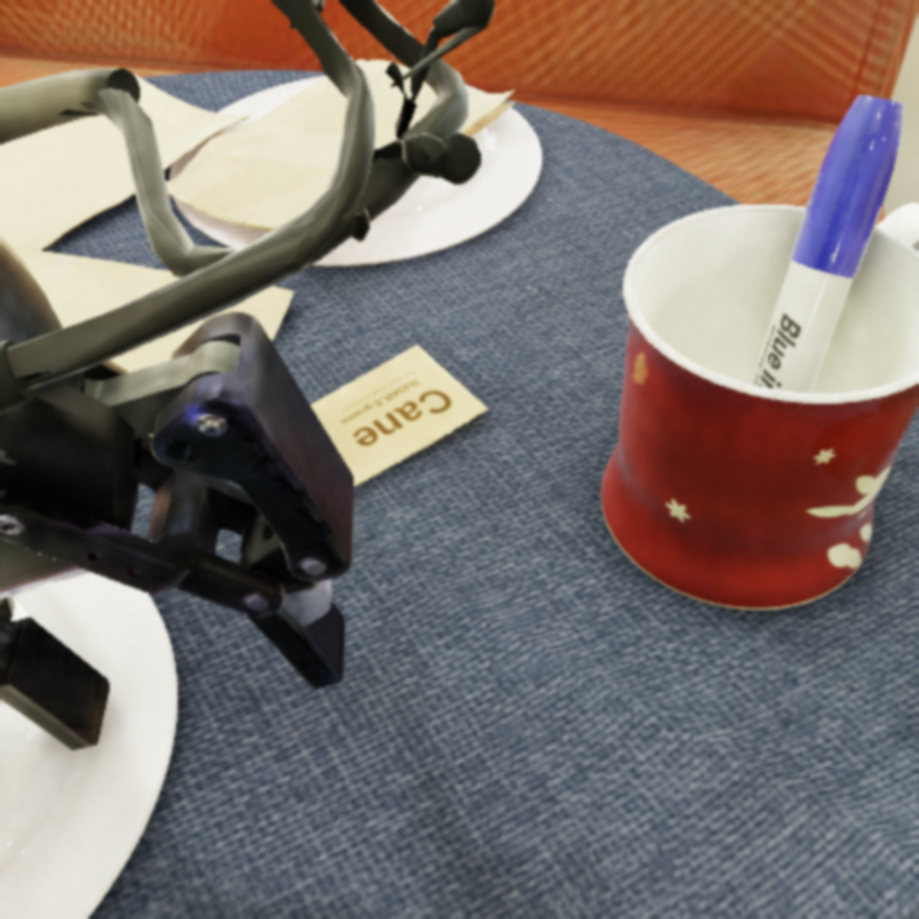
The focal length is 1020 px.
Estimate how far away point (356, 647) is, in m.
0.320
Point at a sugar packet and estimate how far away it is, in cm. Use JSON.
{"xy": [395, 429], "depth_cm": 38.2}
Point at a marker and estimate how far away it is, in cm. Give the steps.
Pixel: (794, 345)
Edge pixels: (770, 321), (828, 340)
Apparent size = √((828 - 770)² + (340 - 321)²) = 61 px
Actual size ≈ 1.9 cm
Depth = focal length × actual size / apparent size = 1020 × 1.9 / 61 = 31.8 cm
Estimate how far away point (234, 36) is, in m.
1.169
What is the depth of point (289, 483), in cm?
20.6
